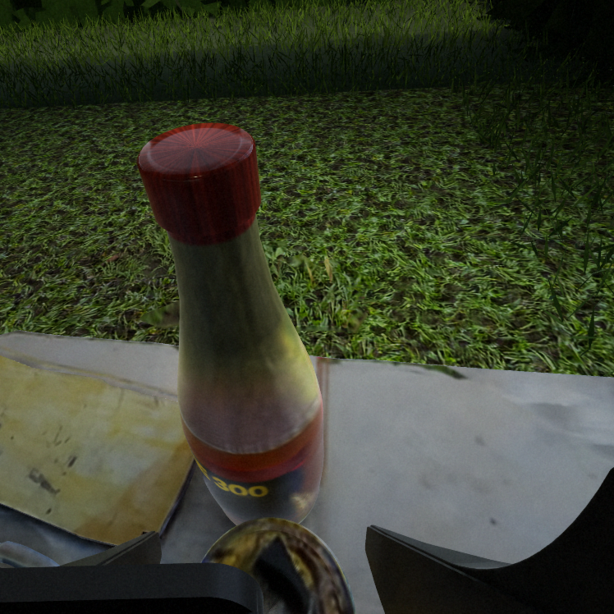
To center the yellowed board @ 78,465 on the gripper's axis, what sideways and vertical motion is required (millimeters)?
114 mm left / 57 mm down
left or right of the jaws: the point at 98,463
left
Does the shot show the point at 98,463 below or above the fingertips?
above
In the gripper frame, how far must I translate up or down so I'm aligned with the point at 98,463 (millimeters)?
55 mm down
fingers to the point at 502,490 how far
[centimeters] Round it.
roughly 16 cm
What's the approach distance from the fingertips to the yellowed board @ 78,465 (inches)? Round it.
roughly 4 in
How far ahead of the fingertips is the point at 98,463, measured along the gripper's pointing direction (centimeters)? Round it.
roughly 10 cm
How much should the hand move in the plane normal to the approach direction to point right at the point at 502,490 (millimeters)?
138 mm right / 50 mm down
